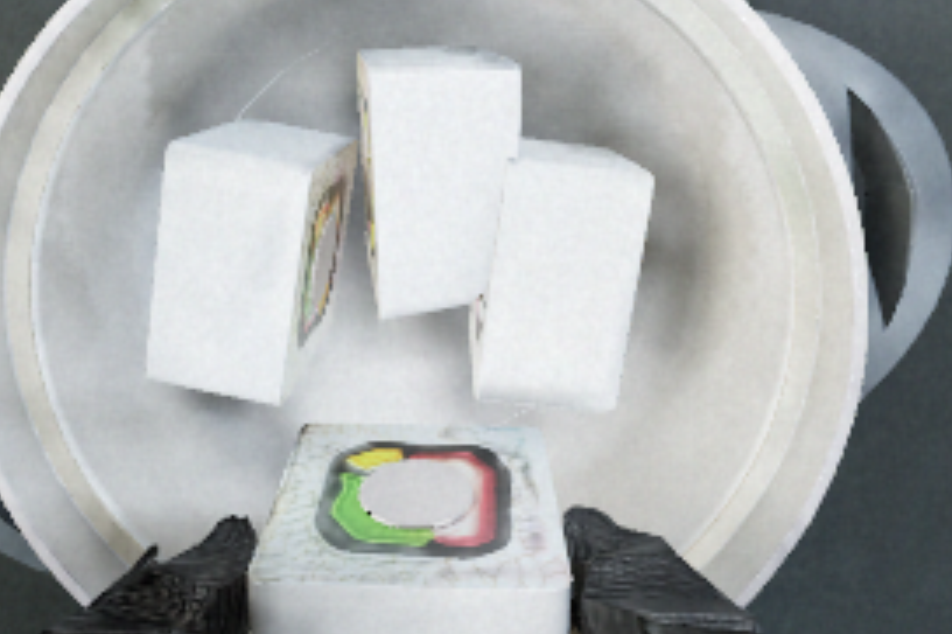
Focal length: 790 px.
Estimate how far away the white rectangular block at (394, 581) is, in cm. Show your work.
True size ≈ 3.8 cm
Edges: (248, 581), (569, 581)
Size in the image = 569 − 248 = 321 px
Depth = focal length × true size / size in the image = 790 × 3.8 / 321 = 9.4 cm
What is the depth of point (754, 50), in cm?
9.8
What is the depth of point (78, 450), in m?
0.116
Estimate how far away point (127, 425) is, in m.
0.130
